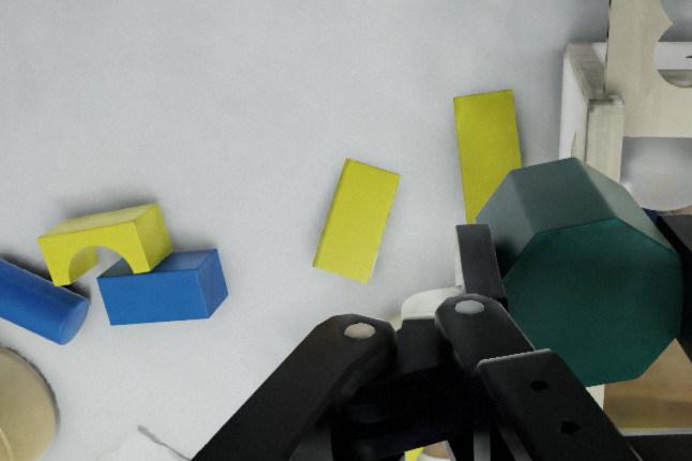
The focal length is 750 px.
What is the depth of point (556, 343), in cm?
15.6
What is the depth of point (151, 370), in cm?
46.5
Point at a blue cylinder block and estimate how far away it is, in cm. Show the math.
Pixel: (51, 305)
Edge pixels: (17, 324), (39, 276)
Apparent size = sqrt((39 - 17)^2 + (324 - 276)^2) = 53 px
Real size: about 2.9 cm
Distance = focal length * real size / apparent size = 750 * 2.9 / 53 = 41.0 cm
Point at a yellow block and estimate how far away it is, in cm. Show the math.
Pixel: (369, 194)
Edge pixels: (340, 275), (374, 166)
Apparent size = sqrt((374 - 340)^2 + (275 - 166)^2) = 114 px
Real size: about 6.0 cm
Distance = focal length * real size / apparent size = 750 * 6.0 / 114 = 39.5 cm
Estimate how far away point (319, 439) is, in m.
0.102
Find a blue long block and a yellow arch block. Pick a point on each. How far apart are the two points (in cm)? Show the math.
Blue long block: pixel (198, 284), depth: about 40.4 cm
Yellow arch block: pixel (118, 234), depth: about 40.2 cm
Gap across the image: about 5.0 cm
Depth gap = 40.4 - 40.2 = 0.2 cm
Total distance = sqrt(gap across the image^2 + depth gap^2) = sqrt(5.0^2 + 0.2^2) = 5.0 cm
